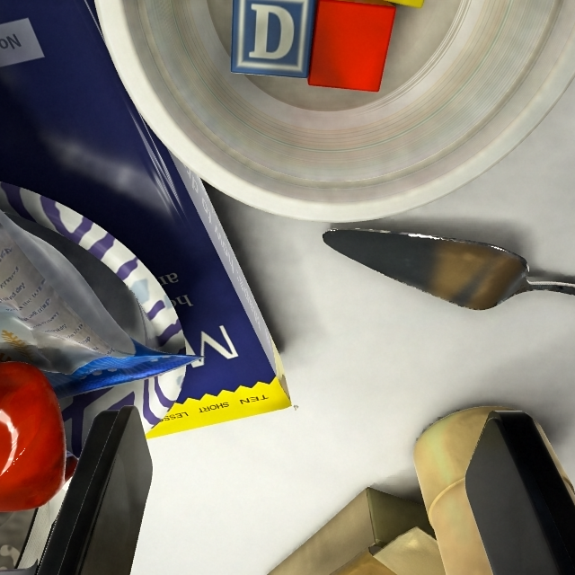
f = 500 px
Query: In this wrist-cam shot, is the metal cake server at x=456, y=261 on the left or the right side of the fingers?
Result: right
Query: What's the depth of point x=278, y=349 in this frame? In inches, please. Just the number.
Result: 12.5
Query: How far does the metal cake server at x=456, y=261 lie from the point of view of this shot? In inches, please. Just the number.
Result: 10.5
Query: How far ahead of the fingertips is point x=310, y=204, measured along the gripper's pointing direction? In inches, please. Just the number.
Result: 4.2
